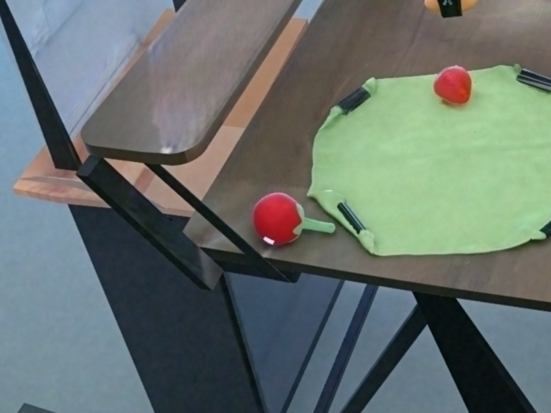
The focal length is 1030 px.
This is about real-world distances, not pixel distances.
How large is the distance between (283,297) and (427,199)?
63.7 centimetres

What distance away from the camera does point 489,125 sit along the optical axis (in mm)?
1138

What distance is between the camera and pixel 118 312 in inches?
63.56

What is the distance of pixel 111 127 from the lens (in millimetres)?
1039

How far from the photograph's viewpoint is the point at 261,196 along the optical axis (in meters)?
1.118

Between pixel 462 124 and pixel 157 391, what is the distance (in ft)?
2.721

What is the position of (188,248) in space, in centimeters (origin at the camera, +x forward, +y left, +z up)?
(106.6, 9.0, -4.3)

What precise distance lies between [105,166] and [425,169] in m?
0.340

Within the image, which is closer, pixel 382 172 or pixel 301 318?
pixel 382 172

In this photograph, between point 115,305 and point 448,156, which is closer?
point 448,156

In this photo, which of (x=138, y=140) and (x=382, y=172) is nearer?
(x=138, y=140)

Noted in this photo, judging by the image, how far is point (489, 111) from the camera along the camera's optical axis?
1.157 metres

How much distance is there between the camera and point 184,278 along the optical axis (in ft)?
4.871

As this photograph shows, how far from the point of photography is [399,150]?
113.1cm

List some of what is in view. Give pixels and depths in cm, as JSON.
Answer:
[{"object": "red strawberry", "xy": [455, 87], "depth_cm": 115.8}, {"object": "green cloth", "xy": [422, 170], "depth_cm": 110.2}, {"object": "red toy vegetable", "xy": [280, 214], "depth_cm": 102.3}]

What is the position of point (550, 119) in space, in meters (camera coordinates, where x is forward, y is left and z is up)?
(1.128, -0.304, 0.096)

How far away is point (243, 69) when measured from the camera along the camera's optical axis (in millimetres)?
1076

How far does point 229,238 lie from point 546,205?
1.055 ft
